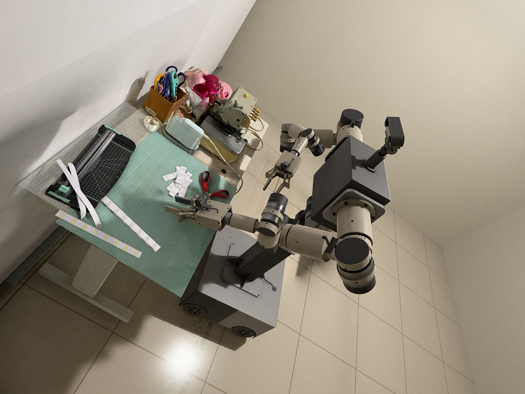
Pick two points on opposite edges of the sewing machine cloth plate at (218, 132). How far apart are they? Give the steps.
Actual span ≈ 21.8 cm
Edge pixels: (203, 121), (242, 149)
Span in the image = √((242 - 203)² + (149 - 121)²) = 48 px
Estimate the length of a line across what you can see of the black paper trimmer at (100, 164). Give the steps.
Actual span ≈ 15.8 cm
Edge pixels: (82, 150), (118, 179)
Span in the image = √((118 - 82)² + (179 - 150)²) = 46 px
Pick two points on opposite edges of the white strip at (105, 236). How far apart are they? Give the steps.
Actual span ≈ 28.1 cm
Edge pixels: (57, 212), (140, 255)
Span in the image = √((140 - 57)² + (255 - 212)²) = 93 px
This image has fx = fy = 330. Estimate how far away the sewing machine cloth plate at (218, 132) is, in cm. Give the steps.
Distance = focal length × actual span / span in the image = 330 × 21.8 / 48 = 149.9 cm
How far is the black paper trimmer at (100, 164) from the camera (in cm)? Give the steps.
Distance = focal length × actual span / span in the image = 330 × 15.8 / 46 = 113.3 cm
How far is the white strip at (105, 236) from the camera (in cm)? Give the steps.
Distance = focal length × actual span / span in the image = 330 × 28.1 / 93 = 99.7 cm
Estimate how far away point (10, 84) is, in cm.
68.6
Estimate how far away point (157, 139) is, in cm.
141.7
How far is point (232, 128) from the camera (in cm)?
157.9
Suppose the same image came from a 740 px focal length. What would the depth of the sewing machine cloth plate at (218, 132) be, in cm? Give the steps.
Distance = focal length × actual span / span in the image = 740 × 21.8 / 48 = 336.1 cm
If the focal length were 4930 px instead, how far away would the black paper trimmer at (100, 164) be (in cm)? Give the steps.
Distance = focal length × actual span / span in the image = 4930 × 15.8 / 46 = 1693.3 cm
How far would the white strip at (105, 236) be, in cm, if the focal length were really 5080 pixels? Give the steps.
Distance = focal length × actual span / span in the image = 5080 × 28.1 / 93 = 1534.9 cm
